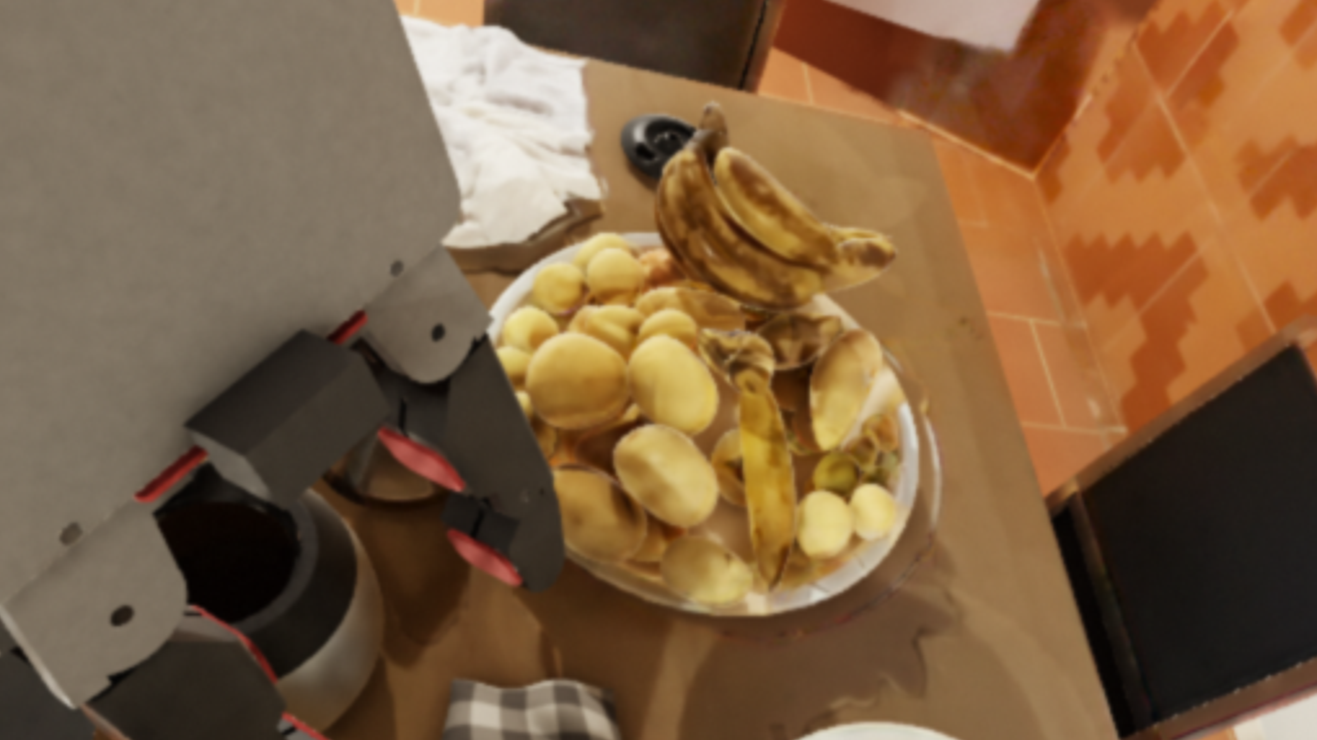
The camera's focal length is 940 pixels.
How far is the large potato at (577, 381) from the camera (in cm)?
56.4
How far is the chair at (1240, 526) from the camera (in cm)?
91.1
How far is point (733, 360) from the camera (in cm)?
58.5
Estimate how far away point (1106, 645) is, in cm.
101.9
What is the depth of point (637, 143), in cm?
81.4
